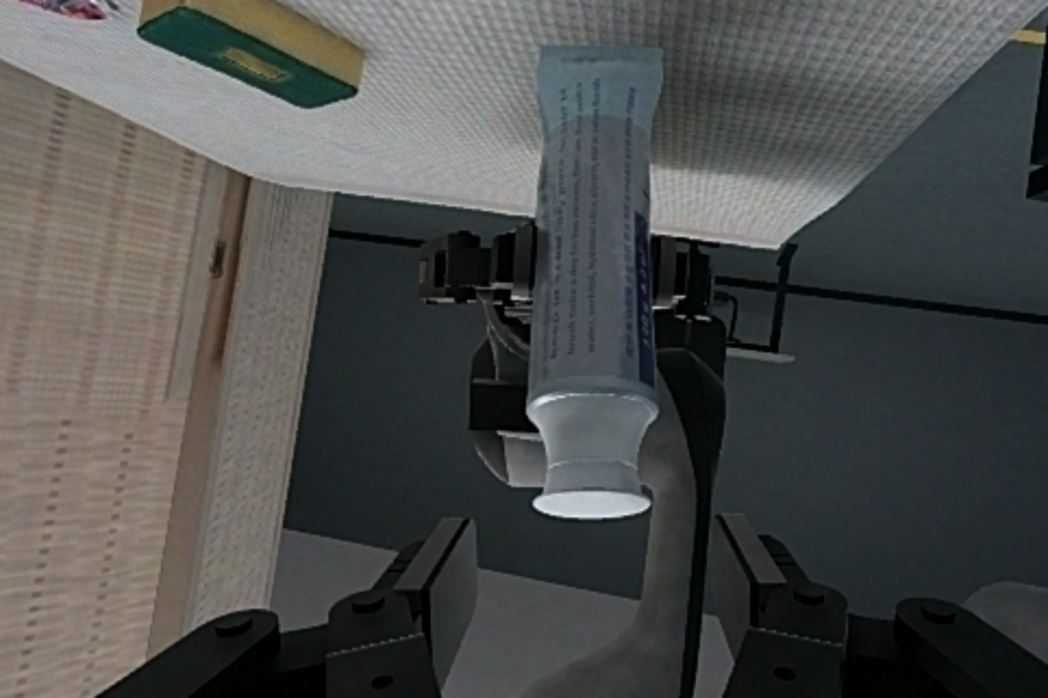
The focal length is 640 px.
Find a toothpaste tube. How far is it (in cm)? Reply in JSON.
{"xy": [603, 383], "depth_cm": 16.4}
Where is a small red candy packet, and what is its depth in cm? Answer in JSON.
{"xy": [66, 1], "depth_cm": 37.8}
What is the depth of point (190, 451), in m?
0.860
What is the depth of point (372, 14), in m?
0.361
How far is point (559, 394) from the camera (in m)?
0.165
